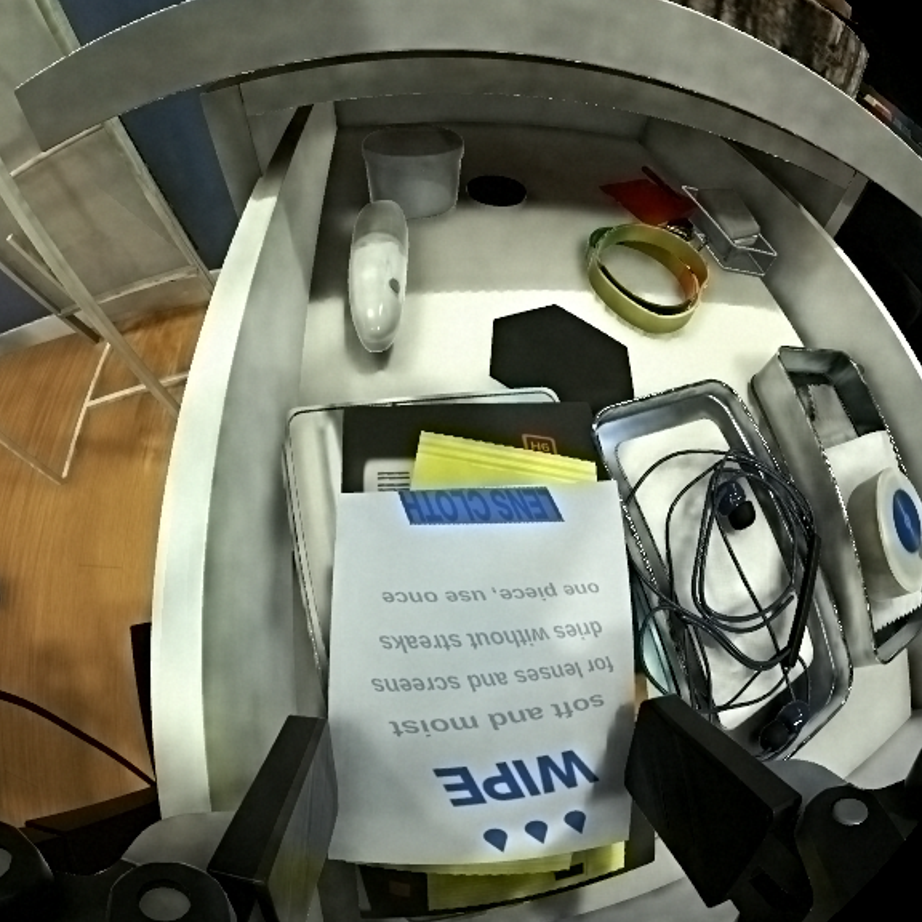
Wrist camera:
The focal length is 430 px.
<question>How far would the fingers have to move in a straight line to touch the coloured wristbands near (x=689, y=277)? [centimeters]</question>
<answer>Approximately 23.5 cm.</answer>
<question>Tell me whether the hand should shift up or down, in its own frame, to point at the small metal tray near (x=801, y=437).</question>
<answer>In the end effector's frame, pointing straight at the small metal tray near (x=801, y=437) requires the gripper to move up.</answer>
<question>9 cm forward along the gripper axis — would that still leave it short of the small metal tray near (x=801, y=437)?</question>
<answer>no</answer>
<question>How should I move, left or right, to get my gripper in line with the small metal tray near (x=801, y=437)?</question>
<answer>Right, I think.</answer>
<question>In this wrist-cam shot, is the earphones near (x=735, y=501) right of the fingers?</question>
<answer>yes</answer>
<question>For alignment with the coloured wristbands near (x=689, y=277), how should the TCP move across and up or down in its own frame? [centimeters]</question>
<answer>In the gripper frame, pointing the fingers straight at the coloured wristbands near (x=689, y=277) calls for a shift of 13.4 cm to the right and 15.5 cm up.</answer>
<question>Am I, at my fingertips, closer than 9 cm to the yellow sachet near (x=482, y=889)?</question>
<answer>yes</answer>
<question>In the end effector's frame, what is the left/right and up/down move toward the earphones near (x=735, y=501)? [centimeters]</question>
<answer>Shift 10.4 cm to the right and 3.9 cm up.</answer>
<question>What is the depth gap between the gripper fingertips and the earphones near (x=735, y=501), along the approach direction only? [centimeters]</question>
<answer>Roughly 6.1 cm.</answer>
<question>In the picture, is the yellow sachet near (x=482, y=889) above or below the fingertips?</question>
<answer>In the picture, the yellow sachet near (x=482, y=889) is below the fingertips.</answer>
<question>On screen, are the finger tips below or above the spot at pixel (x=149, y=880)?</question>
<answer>The finger tips appear above the spot at pixel (x=149, y=880) in the image.</answer>
